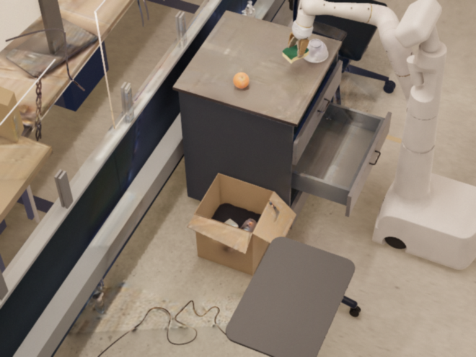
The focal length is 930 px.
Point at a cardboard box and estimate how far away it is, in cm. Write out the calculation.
Position in the image: (275, 211)
Edge pixels: (220, 264), (258, 186)
Span in pixels = sqrt((258 - 220)**2 + (264 - 186)**2) = 87 px
Physical span ~ 45.1 cm
Depth = focal length * physical span / span in pixels = 930 * 45.1 / 87 = 482.1 cm
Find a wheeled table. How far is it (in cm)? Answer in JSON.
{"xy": [285, 276], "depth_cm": 391.0}
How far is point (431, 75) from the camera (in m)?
4.01
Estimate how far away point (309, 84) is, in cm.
435.9
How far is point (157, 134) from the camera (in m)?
4.68
